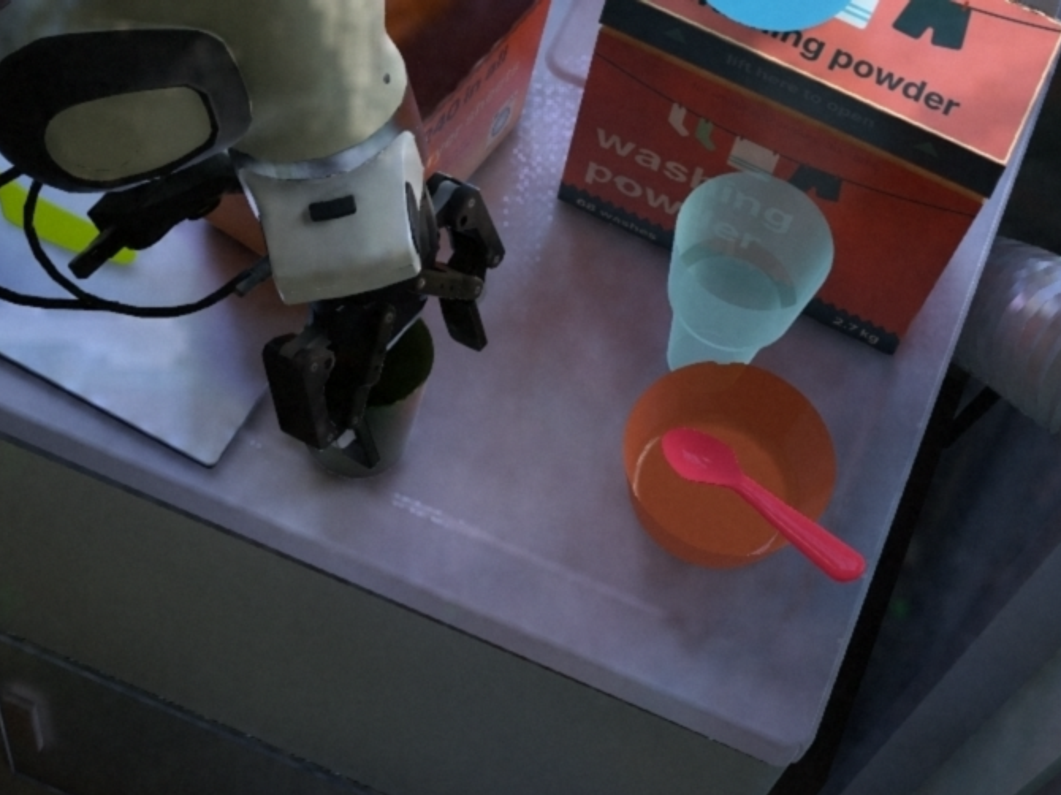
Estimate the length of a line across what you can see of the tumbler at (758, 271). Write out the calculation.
Physical size: about 8.6 cm
Edge pixels: (669, 270), (827, 273)
Size in pixels = sqrt((827 - 669)^2 + (273 - 270)^2) = 158 px
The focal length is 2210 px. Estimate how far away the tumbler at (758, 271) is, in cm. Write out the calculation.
Distance = focal length * physical size / size in pixels = 2210 * 8.6 / 158 = 120.3 cm
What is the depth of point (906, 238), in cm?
120.9
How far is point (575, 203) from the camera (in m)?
1.324
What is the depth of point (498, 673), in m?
1.260
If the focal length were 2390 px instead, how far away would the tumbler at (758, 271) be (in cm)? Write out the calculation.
Distance = focal length * physical size / size in pixels = 2390 * 8.6 / 158 = 130.1 cm
